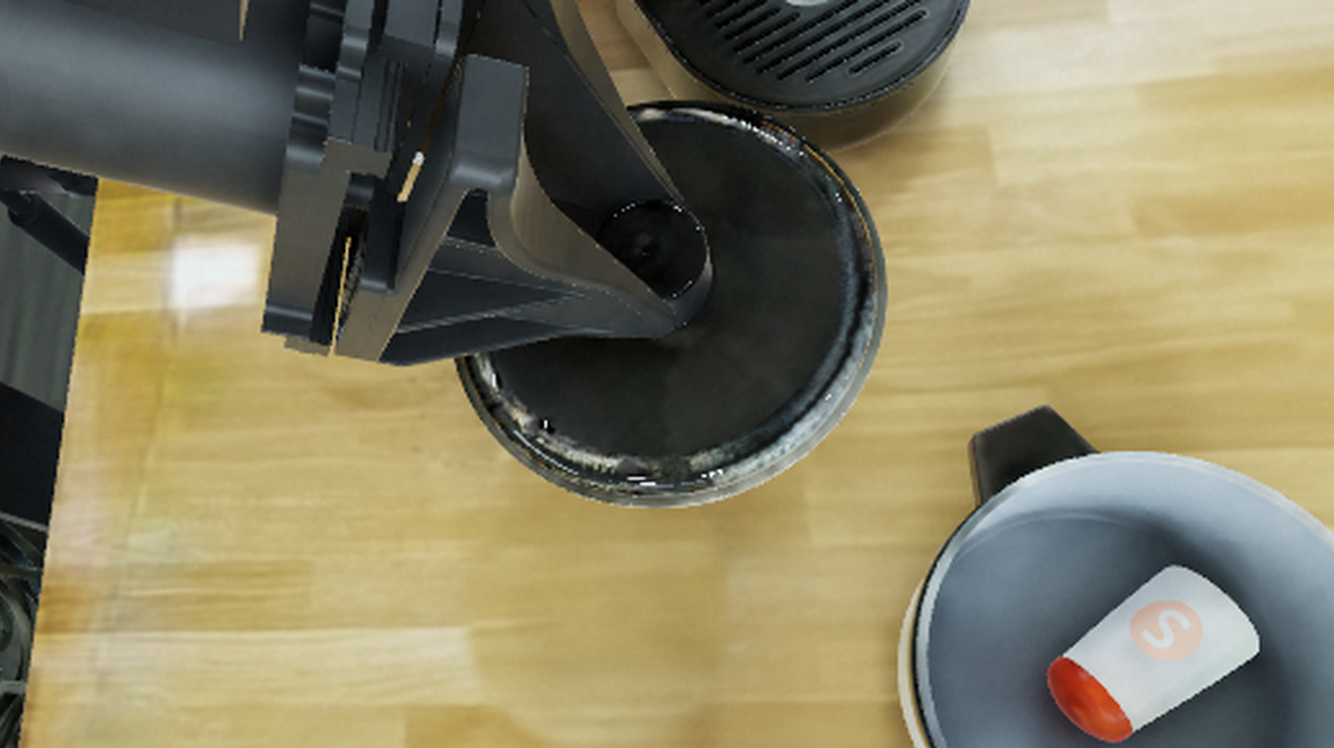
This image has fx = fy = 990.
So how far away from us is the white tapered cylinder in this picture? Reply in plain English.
Approximately 0.293 meters.
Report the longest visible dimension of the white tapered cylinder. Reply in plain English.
Roughly 0.057 meters.
